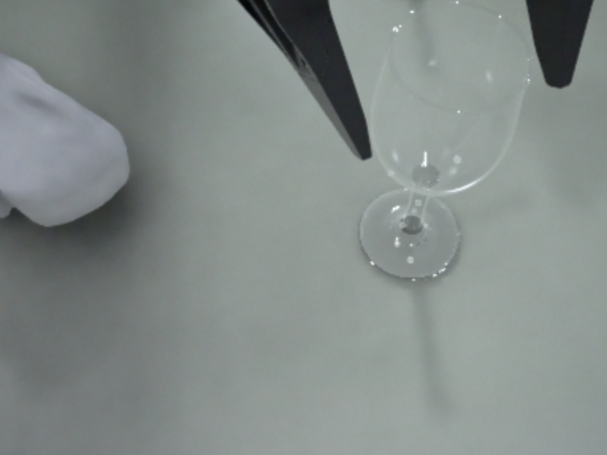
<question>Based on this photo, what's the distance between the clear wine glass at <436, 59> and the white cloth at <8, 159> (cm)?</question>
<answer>approx. 21 cm</answer>
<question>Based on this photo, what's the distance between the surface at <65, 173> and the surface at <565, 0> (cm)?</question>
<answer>approx. 23 cm</answer>
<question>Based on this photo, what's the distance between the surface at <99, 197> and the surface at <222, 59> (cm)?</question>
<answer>approx. 13 cm</answer>
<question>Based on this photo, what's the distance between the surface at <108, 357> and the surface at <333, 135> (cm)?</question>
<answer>approx. 17 cm</answer>
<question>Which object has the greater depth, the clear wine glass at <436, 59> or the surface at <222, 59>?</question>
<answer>the surface at <222, 59></answer>
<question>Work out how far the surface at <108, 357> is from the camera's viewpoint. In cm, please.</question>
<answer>approx. 32 cm</answer>
